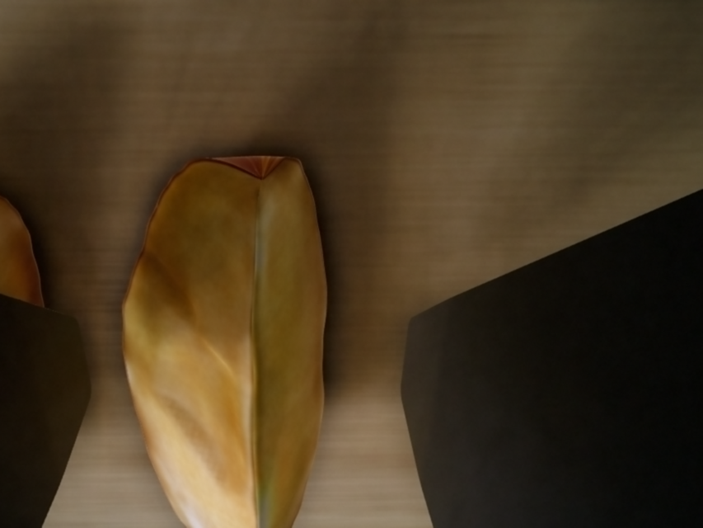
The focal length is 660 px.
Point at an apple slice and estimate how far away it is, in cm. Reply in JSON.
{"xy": [200, 294], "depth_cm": 7.2}
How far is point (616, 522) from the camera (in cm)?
3.2
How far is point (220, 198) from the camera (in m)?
0.064
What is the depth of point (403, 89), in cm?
7.4
